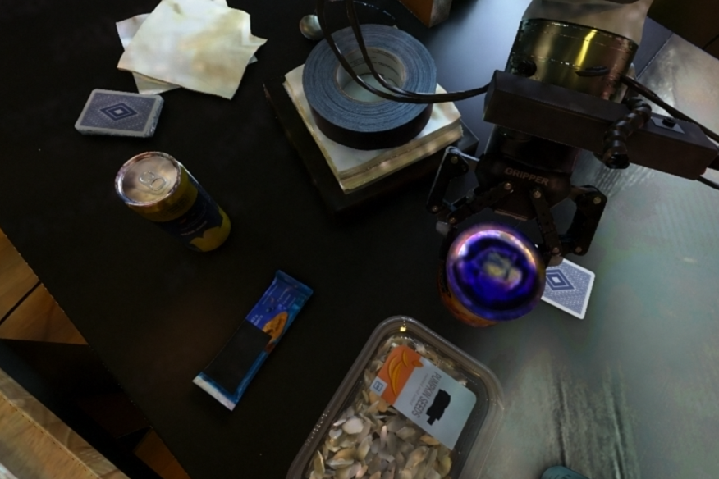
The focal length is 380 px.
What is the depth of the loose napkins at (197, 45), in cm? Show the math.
Real size ≈ 16.5 cm
Endpoints: (140, 27), (248, 62)
Apparent size = sqrt((248 - 140)^2 + (62 - 27)^2) = 114 px
Distance from the camera = focal length * real size / apparent size = 380 * 16.5 / 114 = 55.0 cm
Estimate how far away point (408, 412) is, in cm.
34.7
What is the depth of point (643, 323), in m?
0.469
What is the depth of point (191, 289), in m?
0.438
